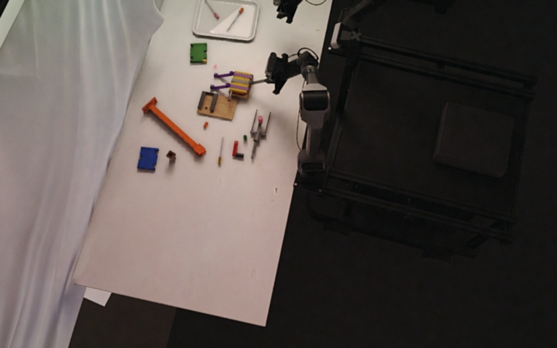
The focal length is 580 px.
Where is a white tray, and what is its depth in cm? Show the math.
Position in the image: (247, 17)
Edges: (195, 14), (257, 21)
Span in pixels = sqrt((257 - 195)^2 + (21 - 14)^2) = 62 px
Physical span ≈ 26.1 cm
Depth = focal length * physical span / span in pixels = 580 * 26.1 / 62 = 244.2 cm
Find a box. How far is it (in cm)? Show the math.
Position in the image: (481, 144)
Edges: (438, 131), (510, 148)
Span in pixels = sqrt((510 - 438)^2 + (148 - 131)^2) = 74 px
Physical span ≈ 26.9 cm
Depth = focal length * physical span / span in pixels = 580 * 26.9 / 74 = 210.8 cm
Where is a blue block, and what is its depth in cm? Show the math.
Position in the image: (146, 161)
Edges: (146, 169), (150, 147)
Span in pixels = sqrt((150 - 146)^2 + (169 - 147)^2) = 22 px
Physical span ≈ 8.7 cm
Depth = focal length * physical span / span in pixels = 580 * 8.7 / 22 = 229.4 cm
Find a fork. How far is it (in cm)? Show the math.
Position in the image: (261, 118)
Edges: (252, 158), (261, 115)
Span in pixels = sqrt((261 - 252)^2 + (158 - 115)^2) = 44 px
Physical span ≈ 16.7 cm
Depth = focal length * physical span / span in pixels = 580 * 16.7 / 44 = 220.1 cm
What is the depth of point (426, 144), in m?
2.264
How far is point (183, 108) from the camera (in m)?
2.306
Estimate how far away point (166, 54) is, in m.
2.389
